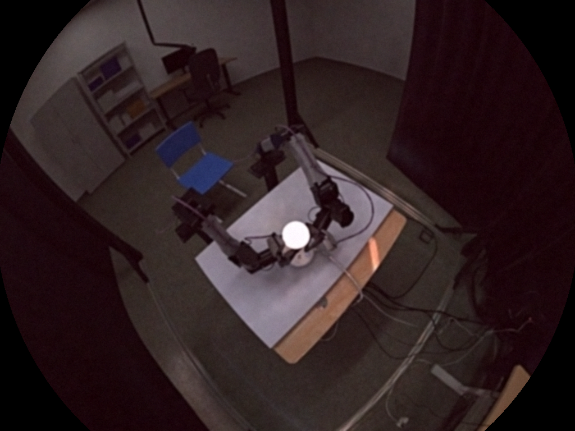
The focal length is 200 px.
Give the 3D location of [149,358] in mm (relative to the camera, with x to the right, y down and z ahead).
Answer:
(-1058, 1092, 1001)

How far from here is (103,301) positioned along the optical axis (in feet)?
3.44

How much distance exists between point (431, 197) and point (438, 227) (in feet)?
1.14

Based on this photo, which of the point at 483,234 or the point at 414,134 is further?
the point at 414,134

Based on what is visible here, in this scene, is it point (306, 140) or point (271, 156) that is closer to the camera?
point (271, 156)

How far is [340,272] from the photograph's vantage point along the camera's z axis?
72.9 cm

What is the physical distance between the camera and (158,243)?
1622mm

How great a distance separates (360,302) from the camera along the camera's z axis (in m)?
1.20

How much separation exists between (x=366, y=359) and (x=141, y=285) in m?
1.89

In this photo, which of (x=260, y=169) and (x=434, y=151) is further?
(x=434, y=151)

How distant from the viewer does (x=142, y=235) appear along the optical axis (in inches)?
66.66

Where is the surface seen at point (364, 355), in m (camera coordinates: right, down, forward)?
(0.489, 0.893, 1.002)

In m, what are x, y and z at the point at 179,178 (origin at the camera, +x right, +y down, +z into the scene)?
(-0.883, -0.302, 1.474)

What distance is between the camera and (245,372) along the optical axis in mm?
1016

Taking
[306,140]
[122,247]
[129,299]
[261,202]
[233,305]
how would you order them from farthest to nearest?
1. [306,140]
2. [129,299]
3. [122,247]
4. [261,202]
5. [233,305]

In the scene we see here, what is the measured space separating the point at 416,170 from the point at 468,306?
50.28 inches

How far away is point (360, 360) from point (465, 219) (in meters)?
1.46

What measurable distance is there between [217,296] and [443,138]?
210.2 cm

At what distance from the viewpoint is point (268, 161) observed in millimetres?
1019

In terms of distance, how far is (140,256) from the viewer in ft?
4.81

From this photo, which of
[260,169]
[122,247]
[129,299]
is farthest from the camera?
[129,299]

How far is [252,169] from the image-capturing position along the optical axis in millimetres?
1017

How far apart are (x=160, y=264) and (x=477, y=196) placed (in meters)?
2.74
